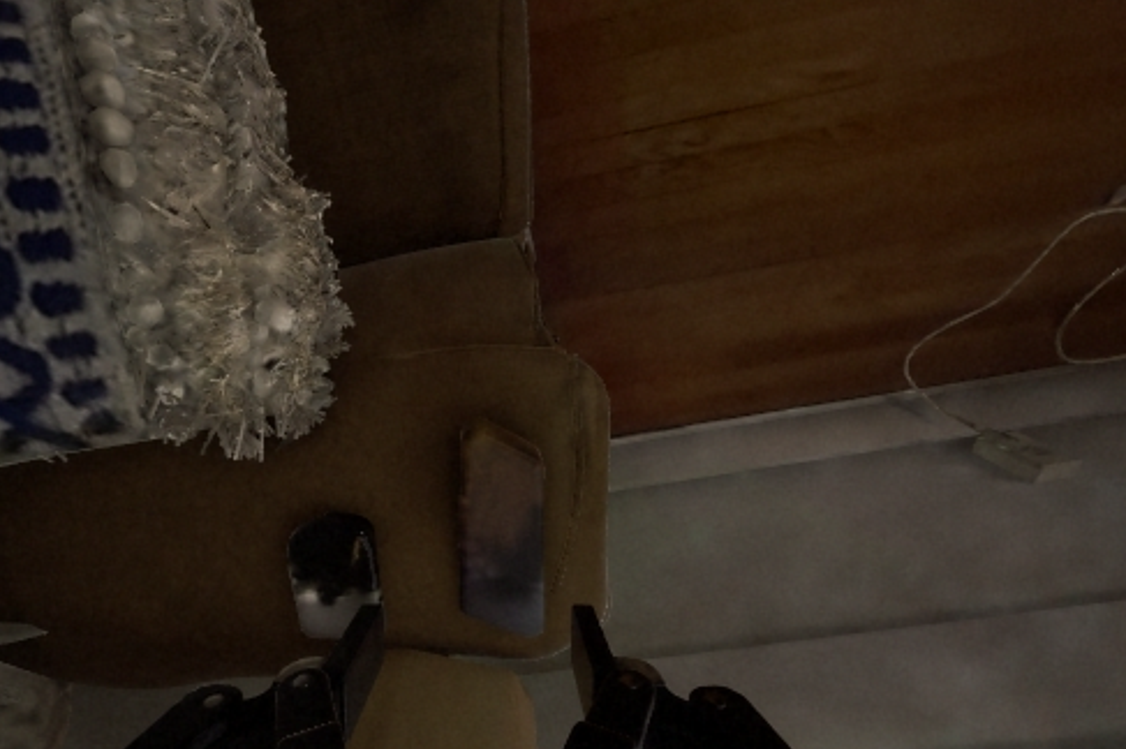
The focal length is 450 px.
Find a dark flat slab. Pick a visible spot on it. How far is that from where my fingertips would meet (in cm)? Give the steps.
Where the fingertips would meet: pixel (477, 624), depth ≈ 16.1 cm
Dark flat slab: pixel (489, 493), depth ≈ 22.4 cm
Ahead = object depth - fingertip depth = 22.4 - 16.1 = 6.3 cm
Right of the fingertips ≈ 0.2 cm
Down from the fingertips ≈ -3.8 cm
Distance = √(ahead² + right² + down²) = √(6.3² + 0.2² + (-3.8)²) = 7.4 cm
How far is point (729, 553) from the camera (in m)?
0.690
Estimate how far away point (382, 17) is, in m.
0.344
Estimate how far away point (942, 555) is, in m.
0.618
